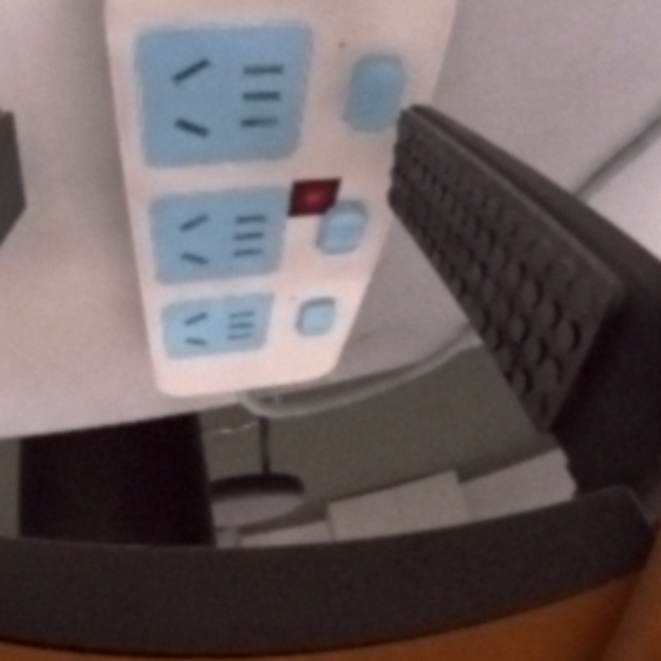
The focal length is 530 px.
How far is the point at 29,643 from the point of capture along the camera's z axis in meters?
0.016

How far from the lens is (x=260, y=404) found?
258 mm

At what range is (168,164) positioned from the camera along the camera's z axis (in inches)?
4.14

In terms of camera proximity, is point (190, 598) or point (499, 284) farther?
point (499, 284)

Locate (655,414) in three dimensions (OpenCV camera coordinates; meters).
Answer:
(0.030, 0.008, 0.043)

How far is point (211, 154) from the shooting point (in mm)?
107

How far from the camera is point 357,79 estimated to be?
0.100 m

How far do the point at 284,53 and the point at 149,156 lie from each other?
0.118ft

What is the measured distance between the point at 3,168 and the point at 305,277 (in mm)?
94

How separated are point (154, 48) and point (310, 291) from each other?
9.2cm

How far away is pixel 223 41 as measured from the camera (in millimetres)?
85

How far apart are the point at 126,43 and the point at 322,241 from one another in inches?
2.93

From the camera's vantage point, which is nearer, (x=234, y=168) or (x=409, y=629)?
(x=409, y=629)

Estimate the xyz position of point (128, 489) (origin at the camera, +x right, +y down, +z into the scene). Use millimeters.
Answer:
(-130, 111, 328)

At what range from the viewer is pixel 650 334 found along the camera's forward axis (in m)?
0.044

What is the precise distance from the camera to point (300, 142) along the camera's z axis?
0.366 ft

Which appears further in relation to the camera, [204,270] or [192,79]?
[204,270]
